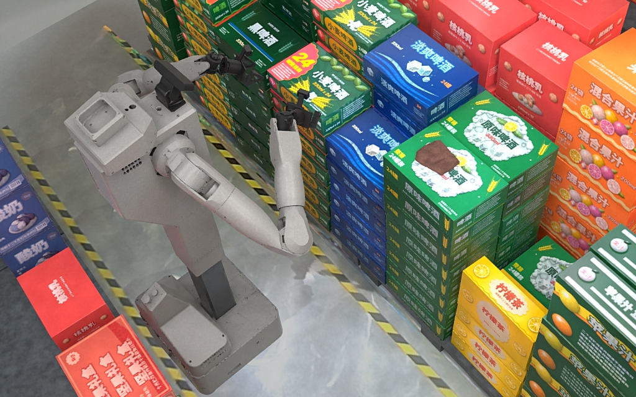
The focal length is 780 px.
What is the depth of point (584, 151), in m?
3.065
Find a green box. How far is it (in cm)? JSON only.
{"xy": [486, 138], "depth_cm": 304.7}
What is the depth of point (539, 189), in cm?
314.6
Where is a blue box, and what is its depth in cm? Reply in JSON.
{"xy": [369, 132], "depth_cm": 343.7}
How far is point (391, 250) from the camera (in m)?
3.520
